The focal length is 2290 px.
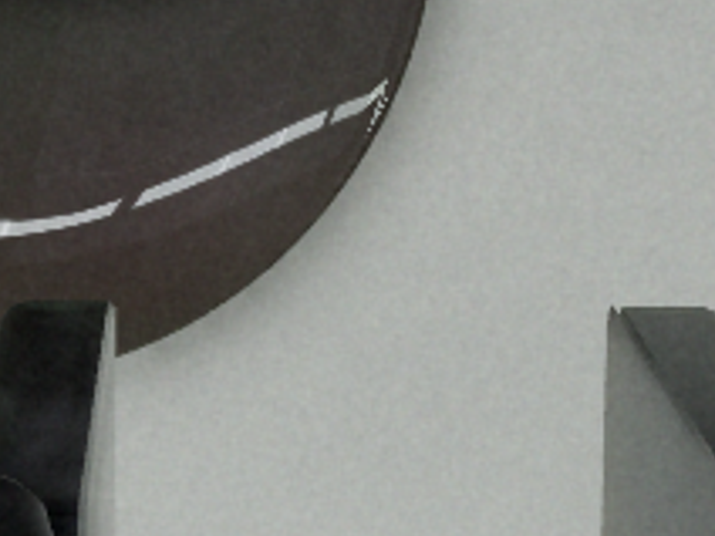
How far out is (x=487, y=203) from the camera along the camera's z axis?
26.9 centimetres

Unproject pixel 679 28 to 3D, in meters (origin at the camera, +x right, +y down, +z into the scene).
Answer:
(0.037, -0.028, 0.264)

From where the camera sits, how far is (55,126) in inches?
10.29

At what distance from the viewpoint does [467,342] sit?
270mm

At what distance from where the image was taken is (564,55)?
26.6 cm

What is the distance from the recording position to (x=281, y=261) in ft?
0.893

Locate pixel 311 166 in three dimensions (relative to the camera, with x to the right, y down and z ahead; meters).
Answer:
(-0.005, -0.012, 0.264)

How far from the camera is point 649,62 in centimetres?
26.5

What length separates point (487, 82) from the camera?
26.8 cm

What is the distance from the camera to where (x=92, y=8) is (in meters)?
0.259

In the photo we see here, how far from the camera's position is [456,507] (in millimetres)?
272

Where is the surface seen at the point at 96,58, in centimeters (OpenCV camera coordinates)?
(-3.0, -2.4, 26.0)
